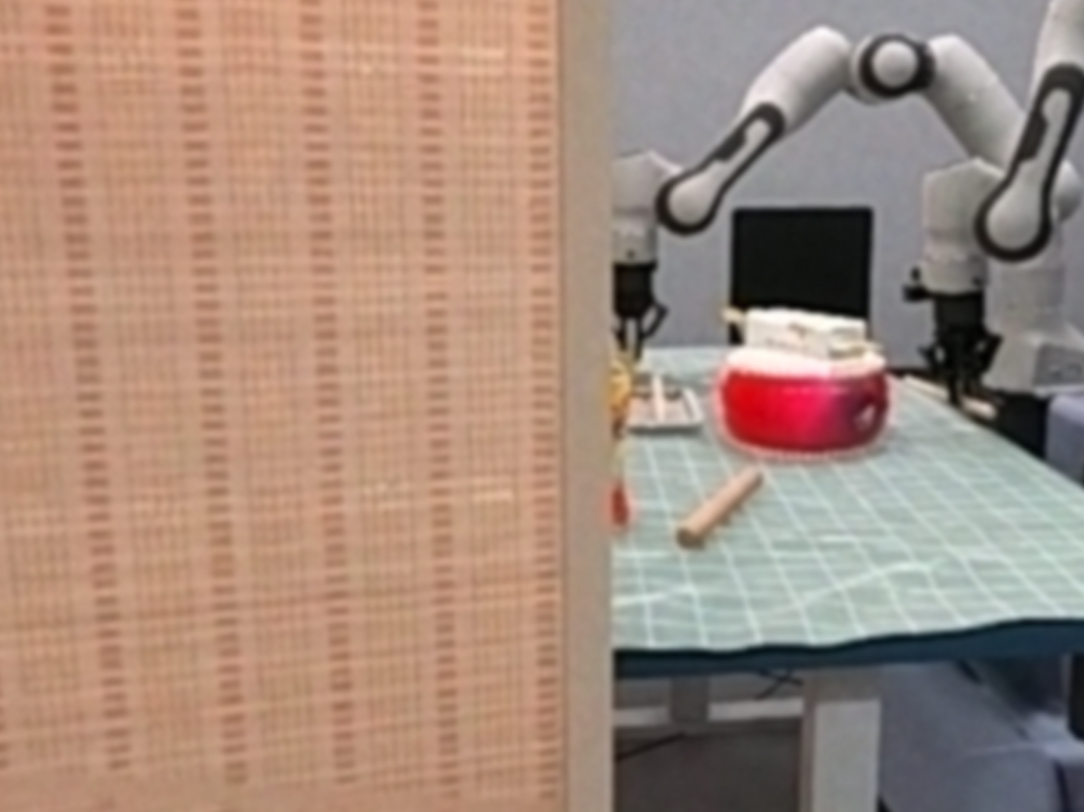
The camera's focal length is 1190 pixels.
<question>How wide is the red drum at (819, 399) (centimeters)?</question>
<answer>13</answer>
<question>What is the length of the red drum at (819, 399) at its widest or tallest, whichever is longer (centimeters)?</question>
<answer>23</answer>
